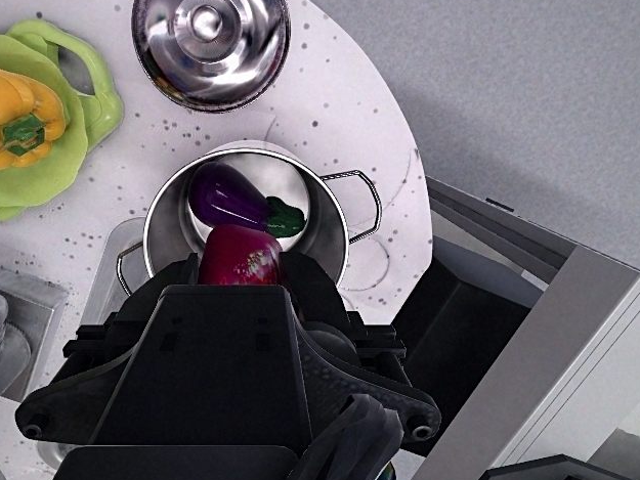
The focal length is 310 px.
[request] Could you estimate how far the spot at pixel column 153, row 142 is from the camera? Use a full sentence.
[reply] In camera coordinates, the spot at pixel column 153, row 142 has a depth of 6.8 in.
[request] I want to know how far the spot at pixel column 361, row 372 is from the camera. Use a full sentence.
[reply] The estimated depth of the spot at pixel column 361, row 372 from the camera is 3.4 in.
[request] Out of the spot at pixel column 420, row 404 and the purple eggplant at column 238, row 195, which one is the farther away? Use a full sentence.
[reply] Of the spot at pixel column 420, row 404 and the purple eggplant at column 238, row 195, the more remote from the camera is the purple eggplant at column 238, row 195.
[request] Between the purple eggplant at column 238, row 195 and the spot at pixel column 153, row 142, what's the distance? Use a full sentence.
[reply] As the crow flies, the purple eggplant at column 238, row 195 to the spot at pixel column 153, row 142 is 2.6 in.
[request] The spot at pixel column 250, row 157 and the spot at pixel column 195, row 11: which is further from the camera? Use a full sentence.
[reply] Out of the spot at pixel column 250, row 157 and the spot at pixel column 195, row 11, the one further from the camera is the spot at pixel column 250, row 157.
